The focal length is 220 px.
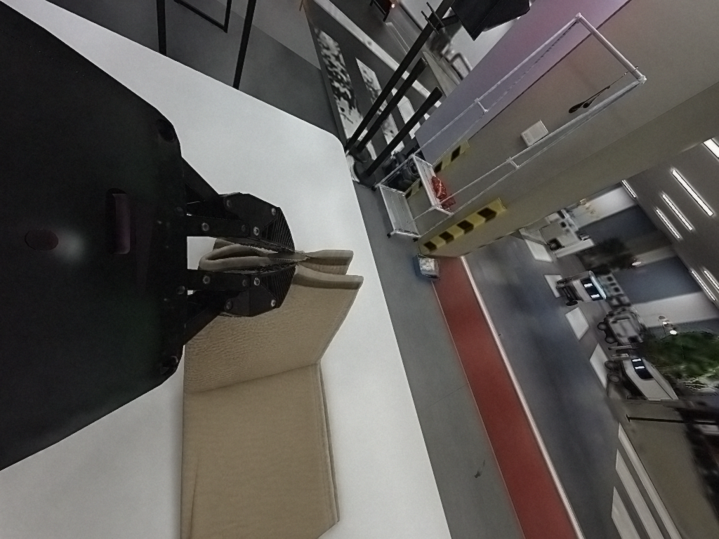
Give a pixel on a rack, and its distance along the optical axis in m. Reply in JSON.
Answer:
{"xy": [395, 220], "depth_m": 2.047}

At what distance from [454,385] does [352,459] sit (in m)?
1.710

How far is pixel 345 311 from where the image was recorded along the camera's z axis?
29.4 cm

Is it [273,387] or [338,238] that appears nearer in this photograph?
[273,387]

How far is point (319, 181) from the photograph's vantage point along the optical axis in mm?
548

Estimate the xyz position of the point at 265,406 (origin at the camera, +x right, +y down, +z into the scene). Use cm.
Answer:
(-12.2, 17.8, 28.6)

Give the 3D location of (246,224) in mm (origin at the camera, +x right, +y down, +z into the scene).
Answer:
(-62, -25, 120)

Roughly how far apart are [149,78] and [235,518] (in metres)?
0.672

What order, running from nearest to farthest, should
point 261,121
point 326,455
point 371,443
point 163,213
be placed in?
point 163,213 < point 326,455 < point 371,443 < point 261,121

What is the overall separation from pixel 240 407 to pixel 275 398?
0.042 m

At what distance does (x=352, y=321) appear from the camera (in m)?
0.440

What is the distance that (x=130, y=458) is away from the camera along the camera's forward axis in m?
0.220

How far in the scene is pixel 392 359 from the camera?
0.461 metres

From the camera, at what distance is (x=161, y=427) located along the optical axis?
0.240 metres

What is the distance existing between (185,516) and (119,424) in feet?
0.369

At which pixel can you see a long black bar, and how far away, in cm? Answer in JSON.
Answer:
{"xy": [425, 106], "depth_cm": 165.9}

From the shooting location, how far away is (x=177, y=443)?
24.3 centimetres

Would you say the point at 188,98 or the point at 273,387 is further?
the point at 188,98

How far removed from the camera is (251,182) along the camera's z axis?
1.414 feet
